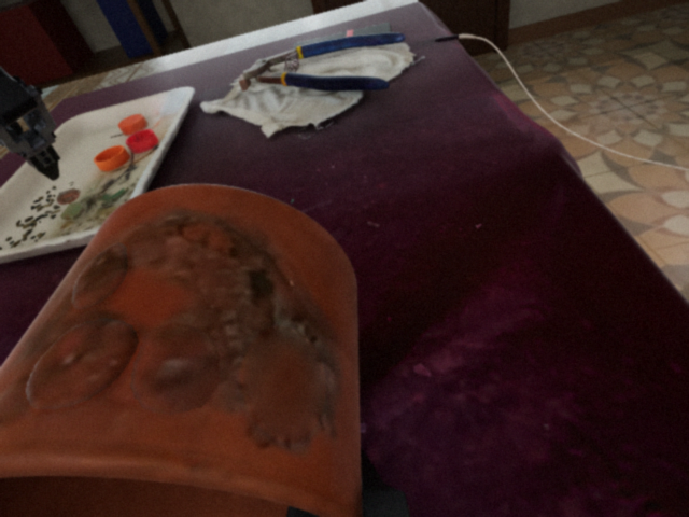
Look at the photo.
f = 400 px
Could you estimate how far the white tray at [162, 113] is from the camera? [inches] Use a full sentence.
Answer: The white tray at [162, 113] has a depth from the camera of 20.4 in.
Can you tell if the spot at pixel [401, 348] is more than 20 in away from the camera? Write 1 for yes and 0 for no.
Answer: 0
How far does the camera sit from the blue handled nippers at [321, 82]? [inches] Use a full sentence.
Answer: The camera is separated from the blue handled nippers at [321, 82] by 16.6 in.
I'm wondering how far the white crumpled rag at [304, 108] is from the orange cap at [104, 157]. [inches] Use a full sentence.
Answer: The orange cap at [104, 157] and the white crumpled rag at [304, 108] sit about 9.1 in from each other.
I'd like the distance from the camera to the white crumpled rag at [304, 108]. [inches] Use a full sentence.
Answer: The camera is separated from the white crumpled rag at [304, 108] by 16.8 in.
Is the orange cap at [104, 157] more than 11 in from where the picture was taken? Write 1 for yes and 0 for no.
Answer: 1
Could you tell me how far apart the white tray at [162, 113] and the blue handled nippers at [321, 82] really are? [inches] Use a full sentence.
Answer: The actual distance between the white tray at [162, 113] and the blue handled nippers at [321, 82] is close to 9.2 in.
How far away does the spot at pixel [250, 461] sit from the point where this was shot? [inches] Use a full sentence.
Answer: Looking through the camera, the spot at pixel [250, 461] is about 3.4 in away.
